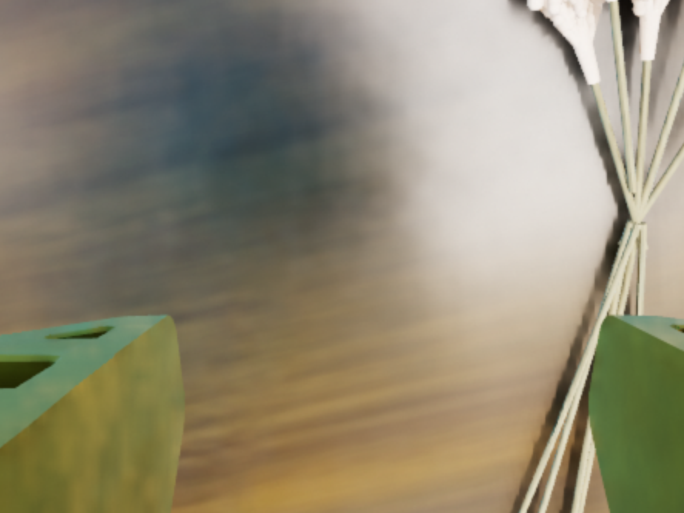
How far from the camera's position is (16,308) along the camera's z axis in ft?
0.709

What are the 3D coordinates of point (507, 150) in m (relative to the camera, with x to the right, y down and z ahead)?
(0.045, -0.029, 0.200)

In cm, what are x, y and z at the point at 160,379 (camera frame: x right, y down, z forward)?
(-1.9, 1.3, 7.6)

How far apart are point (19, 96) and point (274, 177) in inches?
2.79

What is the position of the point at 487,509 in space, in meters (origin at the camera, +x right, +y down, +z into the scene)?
(0.046, 0.080, 0.234)

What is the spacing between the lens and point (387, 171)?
0.202 m

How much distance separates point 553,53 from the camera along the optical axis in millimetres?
193

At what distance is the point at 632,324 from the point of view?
74 millimetres

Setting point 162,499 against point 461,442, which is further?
point 461,442

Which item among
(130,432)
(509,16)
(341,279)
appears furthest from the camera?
(341,279)

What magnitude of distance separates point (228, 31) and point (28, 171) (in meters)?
0.068

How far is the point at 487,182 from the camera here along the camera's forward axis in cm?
20.3

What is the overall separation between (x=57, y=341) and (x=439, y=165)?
149 millimetres

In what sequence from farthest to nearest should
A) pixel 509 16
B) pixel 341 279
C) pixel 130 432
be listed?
pixel 341 279 → pixel 509 16 → pixel 130 432

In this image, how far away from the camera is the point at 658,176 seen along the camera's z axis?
202 mm

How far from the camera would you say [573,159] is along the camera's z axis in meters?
0.201

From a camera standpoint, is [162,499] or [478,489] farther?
[478,489]

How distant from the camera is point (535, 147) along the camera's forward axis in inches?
7.87

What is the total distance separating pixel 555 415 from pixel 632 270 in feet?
0.168

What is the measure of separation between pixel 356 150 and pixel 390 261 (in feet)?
0.108

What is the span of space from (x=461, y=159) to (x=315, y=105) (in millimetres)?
42

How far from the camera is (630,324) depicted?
7.4 centimetres

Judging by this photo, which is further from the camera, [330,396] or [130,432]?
[330,396]
